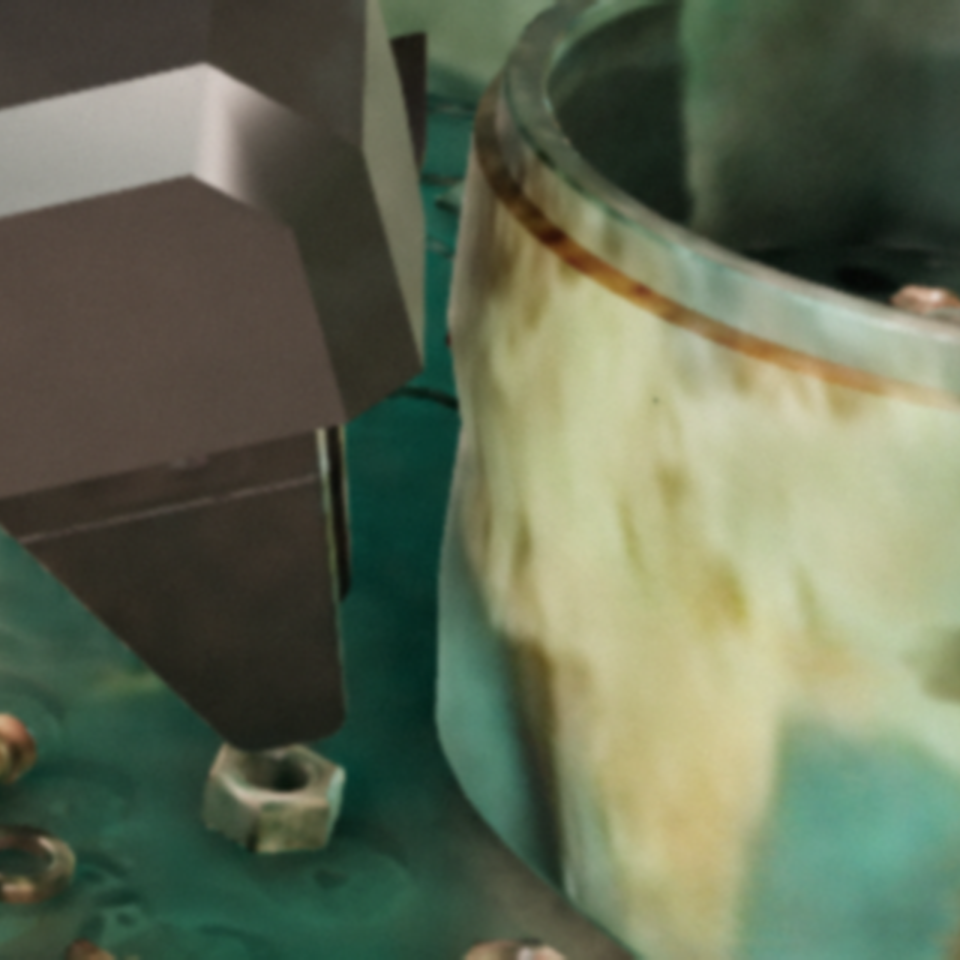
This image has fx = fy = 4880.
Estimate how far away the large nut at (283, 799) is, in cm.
46.0
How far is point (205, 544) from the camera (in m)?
0.437
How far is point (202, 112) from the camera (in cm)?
34.1
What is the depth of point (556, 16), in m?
0.469
